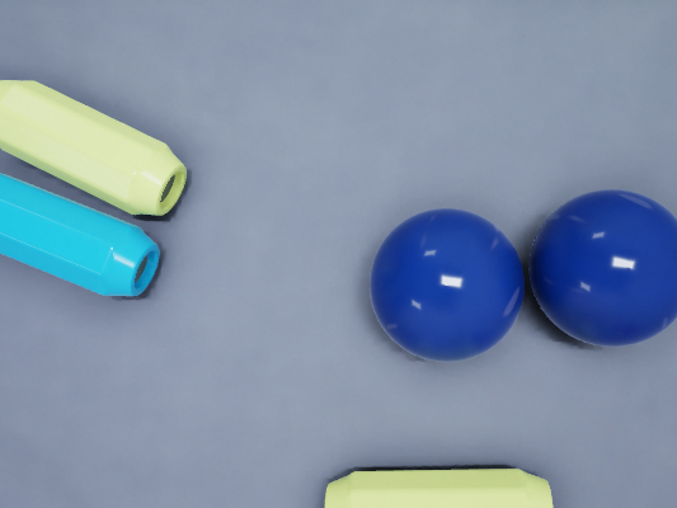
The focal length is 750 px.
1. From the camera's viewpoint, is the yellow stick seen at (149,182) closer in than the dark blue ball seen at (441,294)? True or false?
False.
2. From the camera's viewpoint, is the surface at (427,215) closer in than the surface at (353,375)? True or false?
True.
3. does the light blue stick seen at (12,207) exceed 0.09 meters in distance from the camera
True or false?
True.
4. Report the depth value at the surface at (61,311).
0.199 meters.
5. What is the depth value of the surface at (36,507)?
0.198 meters.
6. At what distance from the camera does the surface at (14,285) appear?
0.201 meters.
